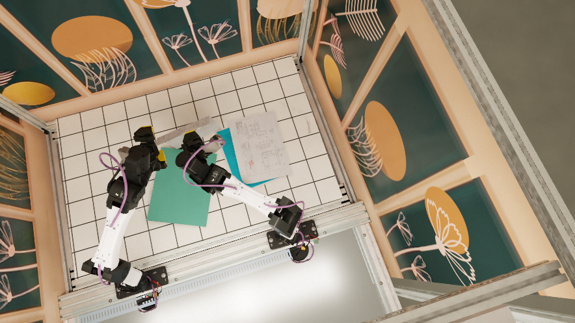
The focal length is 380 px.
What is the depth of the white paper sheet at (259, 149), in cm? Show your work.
Real size ≈ 29.4 cm
Opposite edges: (251, 115), (267, 179)
Apparent size = √((267 - 251)² + (179 - 115)²) = 66 px
Distance = focal length · real size / apparent size = 380 · 29.4 / 66 = 169.3 cm
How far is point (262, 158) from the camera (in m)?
1.60
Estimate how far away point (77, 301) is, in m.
1.44
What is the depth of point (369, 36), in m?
1.05
